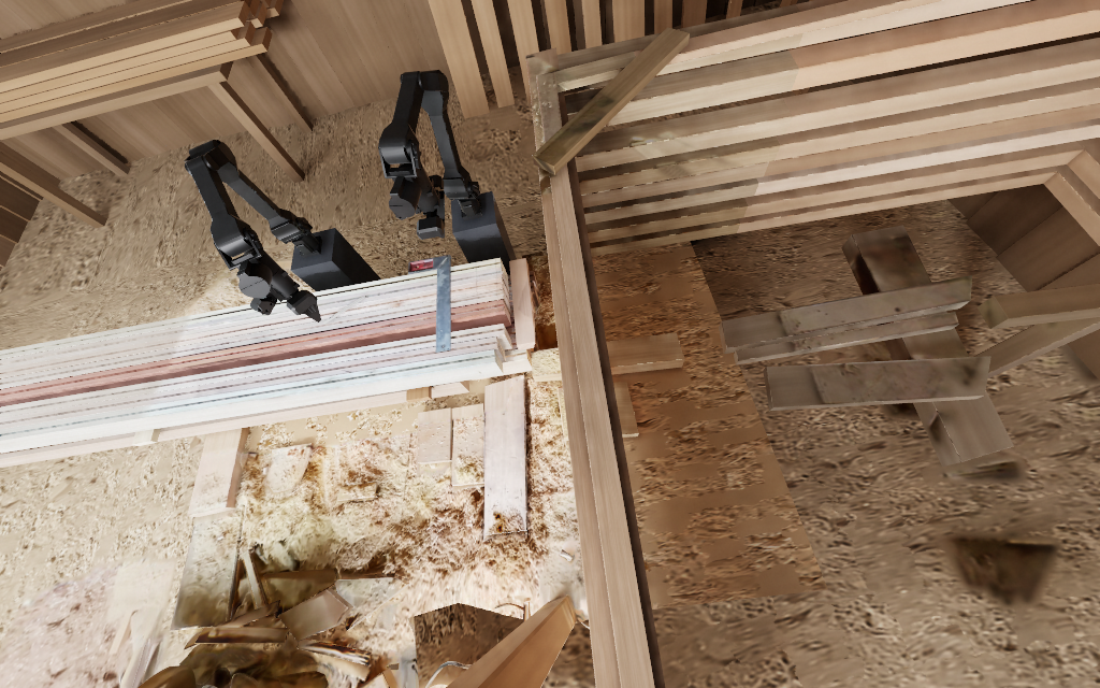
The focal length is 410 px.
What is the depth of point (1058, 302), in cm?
104.6
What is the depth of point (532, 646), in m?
0.54
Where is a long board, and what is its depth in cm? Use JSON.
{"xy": [511, 397], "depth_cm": 120.9}
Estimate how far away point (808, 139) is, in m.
0.94
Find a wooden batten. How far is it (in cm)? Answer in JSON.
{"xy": [622, 92], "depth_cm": 71.9}
